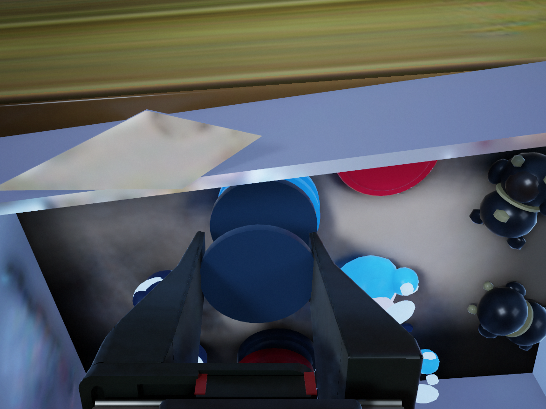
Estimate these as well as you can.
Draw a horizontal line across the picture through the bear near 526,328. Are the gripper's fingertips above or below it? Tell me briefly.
In the picture, the gripper's fingertips are above the bear near 526,328.
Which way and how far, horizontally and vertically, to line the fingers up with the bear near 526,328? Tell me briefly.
Move 13.0 cm to the right and 4.6 cm down to align with the bear near 526,328.
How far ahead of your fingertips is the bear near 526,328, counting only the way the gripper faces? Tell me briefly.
About 1.3 cm, forward only.
